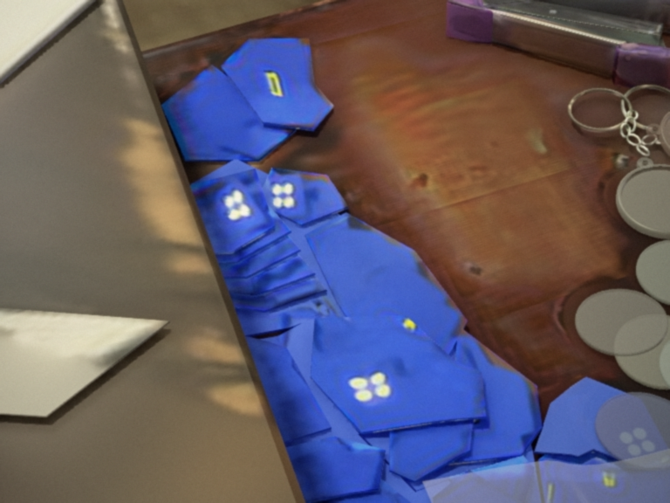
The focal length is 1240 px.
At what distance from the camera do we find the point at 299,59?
2.053ft

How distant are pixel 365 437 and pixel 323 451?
0.018m

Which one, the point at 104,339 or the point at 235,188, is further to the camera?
the point at 235,188

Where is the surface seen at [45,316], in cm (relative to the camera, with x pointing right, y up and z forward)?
(-6.5, -1.5, 27.8)

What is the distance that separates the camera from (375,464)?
45.9 cm

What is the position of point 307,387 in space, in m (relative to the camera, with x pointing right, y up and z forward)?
(-0.011, -0.053, 0.487)

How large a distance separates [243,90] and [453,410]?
0.217m

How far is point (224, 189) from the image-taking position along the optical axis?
0.549m

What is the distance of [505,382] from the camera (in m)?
0.483

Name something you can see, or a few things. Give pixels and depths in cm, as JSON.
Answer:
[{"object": "translucent disc", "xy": [616, 326], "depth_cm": 49.9}, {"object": "blue fabric tag", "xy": [429, 442], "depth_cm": 46.5}, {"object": "flat white pointed strip", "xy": [45, 358], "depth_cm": 27.0}]

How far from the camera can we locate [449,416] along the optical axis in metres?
0.467

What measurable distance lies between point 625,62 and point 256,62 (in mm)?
182

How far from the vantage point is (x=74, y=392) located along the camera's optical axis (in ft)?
0.864

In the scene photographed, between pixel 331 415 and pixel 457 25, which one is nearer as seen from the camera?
pixel 331 415

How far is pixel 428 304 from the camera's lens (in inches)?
20.13

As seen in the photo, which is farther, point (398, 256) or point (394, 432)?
point (398, 256)

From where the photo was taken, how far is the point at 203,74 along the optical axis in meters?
0.623
